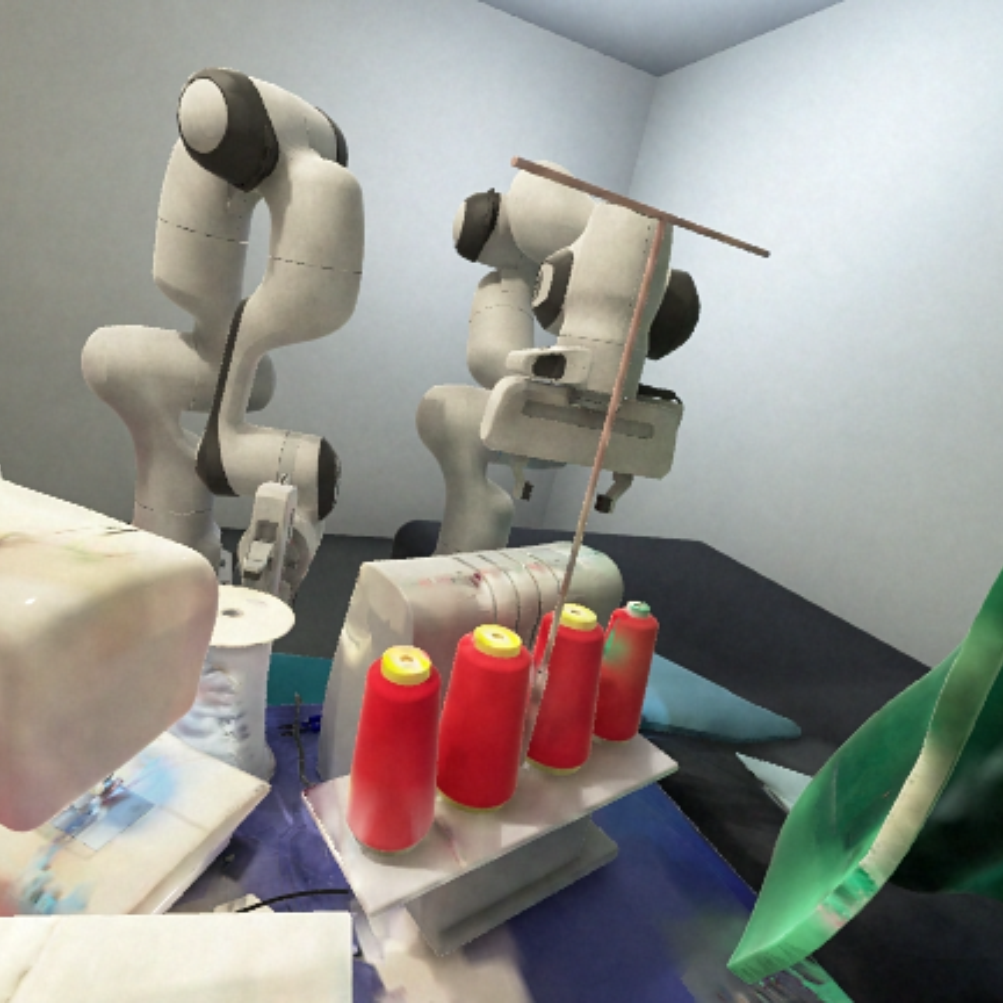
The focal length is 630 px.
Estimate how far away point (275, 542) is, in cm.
68.7
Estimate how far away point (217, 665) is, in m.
0.571
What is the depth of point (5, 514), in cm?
40.2
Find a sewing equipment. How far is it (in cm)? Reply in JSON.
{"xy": [542, 813], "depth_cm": 46.0}
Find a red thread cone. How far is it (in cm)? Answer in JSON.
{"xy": [405, 802], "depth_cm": 38.8}
